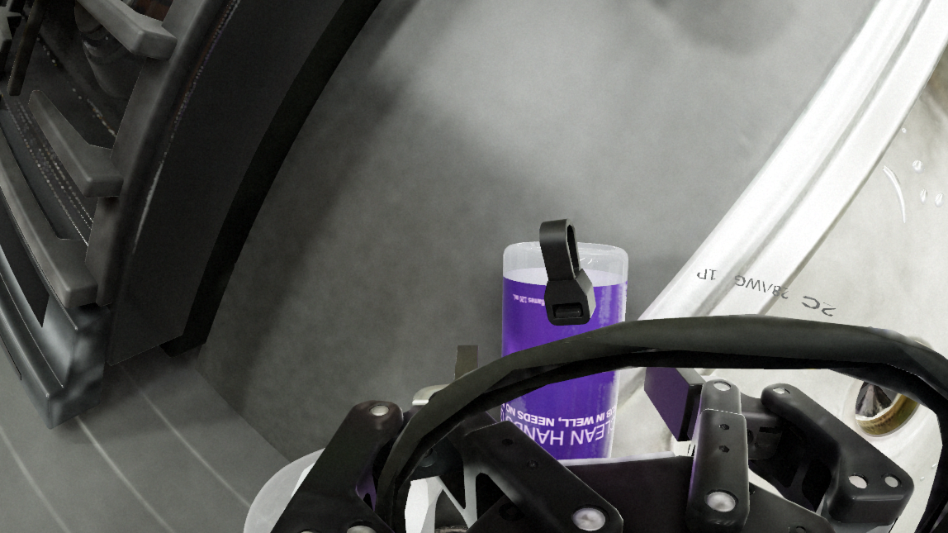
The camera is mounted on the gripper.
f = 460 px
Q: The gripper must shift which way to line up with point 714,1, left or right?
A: right
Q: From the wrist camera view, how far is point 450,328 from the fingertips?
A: 0.065 meters
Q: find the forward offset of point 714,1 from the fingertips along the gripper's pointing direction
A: 0.026 meters
